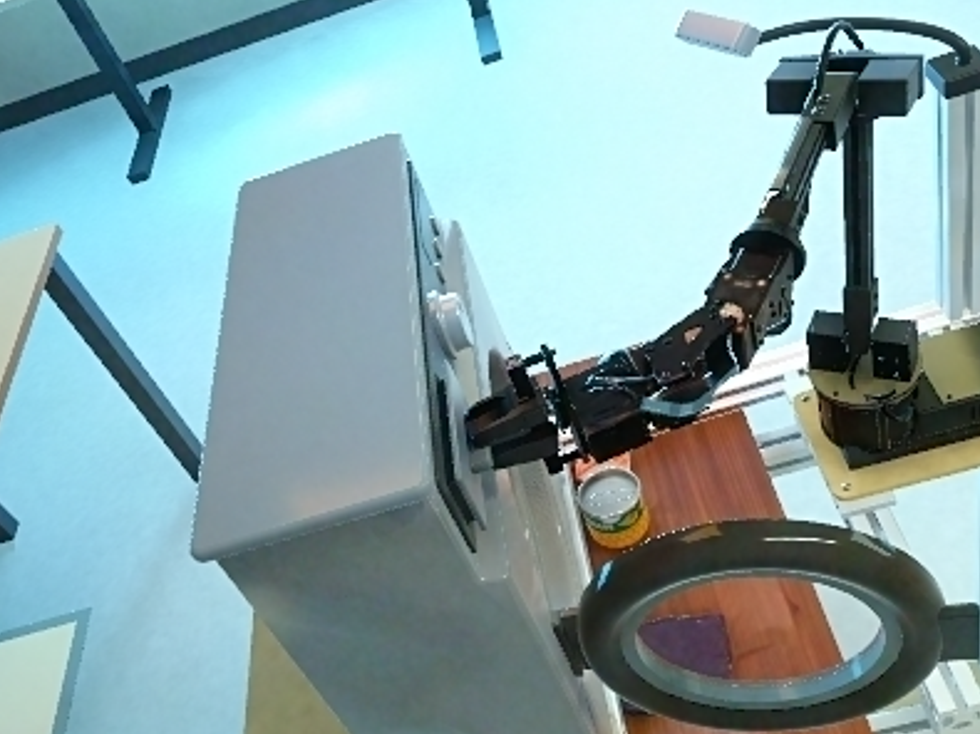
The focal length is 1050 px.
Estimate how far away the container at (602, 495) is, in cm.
108.4
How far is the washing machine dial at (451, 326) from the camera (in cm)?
73.0
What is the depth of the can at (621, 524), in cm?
108.5
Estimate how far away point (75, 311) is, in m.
2.092
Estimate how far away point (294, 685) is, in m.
1.267
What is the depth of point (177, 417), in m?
2.362
